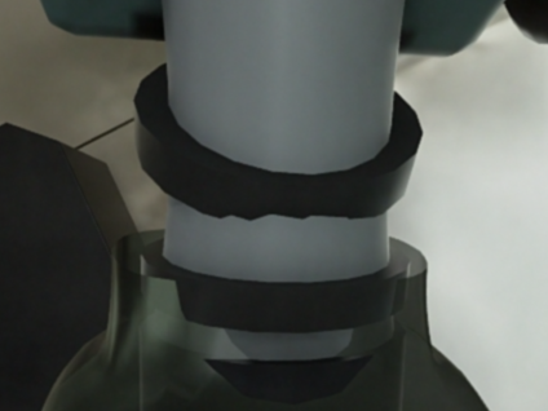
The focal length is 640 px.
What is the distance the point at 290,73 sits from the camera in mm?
68

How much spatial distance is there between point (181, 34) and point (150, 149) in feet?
0.043

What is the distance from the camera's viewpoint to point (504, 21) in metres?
0.271

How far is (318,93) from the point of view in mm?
68

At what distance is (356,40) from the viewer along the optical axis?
69mm

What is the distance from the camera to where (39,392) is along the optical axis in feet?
3.134

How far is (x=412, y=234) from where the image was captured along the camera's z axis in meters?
0.267

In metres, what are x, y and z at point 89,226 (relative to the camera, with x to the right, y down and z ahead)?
(-0.277, 0.033, 0.972)

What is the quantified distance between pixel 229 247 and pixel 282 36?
0.023 metres

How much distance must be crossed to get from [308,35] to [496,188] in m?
0.212

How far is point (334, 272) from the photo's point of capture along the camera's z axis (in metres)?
0.071

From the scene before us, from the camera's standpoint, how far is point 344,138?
0.070 metres

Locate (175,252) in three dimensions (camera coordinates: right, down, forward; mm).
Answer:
(-12, 6, 76)

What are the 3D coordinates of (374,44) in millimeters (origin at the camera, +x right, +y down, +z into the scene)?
(11, -17, 71)

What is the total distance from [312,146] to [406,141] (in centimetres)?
1.5

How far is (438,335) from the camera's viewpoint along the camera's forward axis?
263 mm
